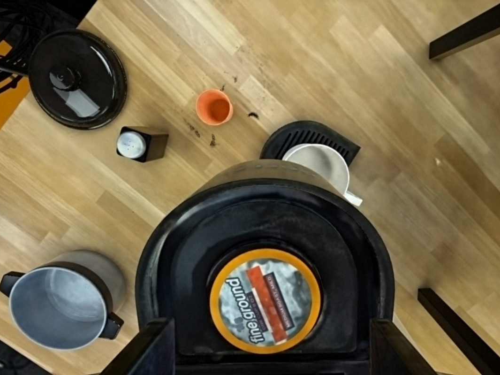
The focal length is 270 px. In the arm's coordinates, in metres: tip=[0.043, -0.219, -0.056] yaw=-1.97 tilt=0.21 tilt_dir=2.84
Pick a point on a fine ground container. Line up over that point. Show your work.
Fine ground container: pixel (269, 289)
Spot straight below the gripper: (272, 303)
Offset right in the image ≈ -0.002 m
Offset up in the image ≈ 0.007 m
Image right, in the arm's axes = (cos(yaw), sin(yaw)) = (cos(-1.97), sin(-1.97)) = (-0.389, -0.921)
Image up, in the arm's axes = (-sin(yaw), cos(yaw)) = (0.921, -0.389)
Move = offset right × image right + offset up × image up = -0.002 × (-0.389, -0.921) + 0.007 × (0.921, -0.389) = (0.007, -0.001) m
Target = tip + move = (0.043, -0.219) + (0.007, -0.001) = (0.050, -0.220) m
Length of the move = √(0.007² + (-0.001)²) = 0.007 m
Lined up before the move (within 0.02 m)? 0.007 < 0.02, so yes
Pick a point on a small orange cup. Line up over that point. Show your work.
Small orange cup: pixel (220, 106)
Spot straight below the gripper: (272, 303)
Offset right in the image ≈ -0.068 m
Offset up in the image ≈ 0.106 m
Image right, in the arm's axes = (cos(yaw), sin(yaw)) = (cos(-1.97), sin(-1.97)) = (-0.389, -0.921)
Image up, in the arm's axes = (-sin(yaw), cos(yaw)) = (0.921, -0.389)
Move = offset right × image right + offset up × image up = -0.068 × (-0.389, -0.921) + 0.106 × (0.921, -0.389) = (0.124, 0.021) m
Target = tip + move = (0.043, -0.219) + (0.124, 0.021) = (0.167, -0.198) m
Length of the move = √(0.124² + 0.021²) = 0.126 m
Lined up before the move (within 0.02 m)? 0.126 ≥ 0.02, so no
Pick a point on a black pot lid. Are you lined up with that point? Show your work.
Black pot lid: pixel (67, 88)
Spot straight below the gripper: (272, 303)
Offset right in the image ≈ -0.247 m
Offset up in the image ≈ 0.124 m
Image right, in the arm's axes = (cos(yaw), sin(yaw)) = (cos(-1.97), sin(-1.97)) = (-0.389, -0.921)
Image up, in the arm's axes = (-sin(yaw), cos(yaw)) = (0.921, -0.389)
Move = offset right × image right + offset up × image up = -0.247 × (-0.389, -0.921) + 0.124 × (0.921, -0.389) = (0.210, 0.179) m
Target = tip + move = (0.043, -0.219) + (0.210, 0.179) = (0.253, -0.040) m
Length of the move = √(0.210² + 0.179²) = 0.276 m
Lined up (within 0.02 m)? 0.276 ≥ 0.02, so no
